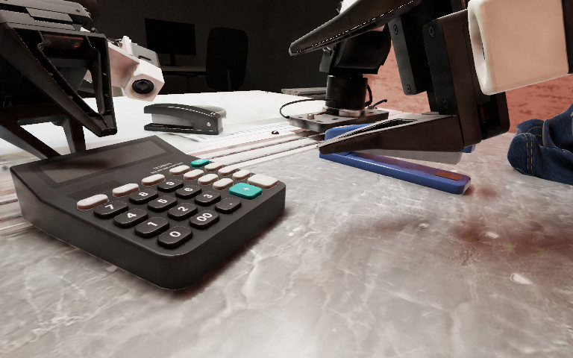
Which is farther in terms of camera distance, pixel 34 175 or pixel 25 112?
pixel 25 112

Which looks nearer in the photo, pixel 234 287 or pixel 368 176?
pixel 234 287

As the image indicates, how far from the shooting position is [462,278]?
16.8 centimetres

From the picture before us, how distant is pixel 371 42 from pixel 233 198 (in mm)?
343

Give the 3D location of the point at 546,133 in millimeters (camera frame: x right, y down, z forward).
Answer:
(300, -53, 364)

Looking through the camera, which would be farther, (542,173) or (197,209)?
(542,173)

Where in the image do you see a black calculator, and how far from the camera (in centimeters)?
[133,228], 16.0 centimeters

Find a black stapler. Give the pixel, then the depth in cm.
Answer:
(198, 120), 42.1 cm

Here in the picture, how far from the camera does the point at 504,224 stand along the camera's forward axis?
229mm

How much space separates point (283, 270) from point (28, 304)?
0.376 feet

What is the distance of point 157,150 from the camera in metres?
0.263

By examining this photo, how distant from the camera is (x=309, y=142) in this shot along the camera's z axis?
0.433m

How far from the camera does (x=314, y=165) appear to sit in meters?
0.337

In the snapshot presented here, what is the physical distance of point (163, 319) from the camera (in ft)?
0.435

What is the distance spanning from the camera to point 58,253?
0.172 m

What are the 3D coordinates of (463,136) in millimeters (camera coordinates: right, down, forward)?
(97, -23, 172)

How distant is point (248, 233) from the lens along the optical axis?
0.632 feet

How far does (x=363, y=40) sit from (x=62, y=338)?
43.6 centimetres

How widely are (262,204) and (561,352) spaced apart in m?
0.155
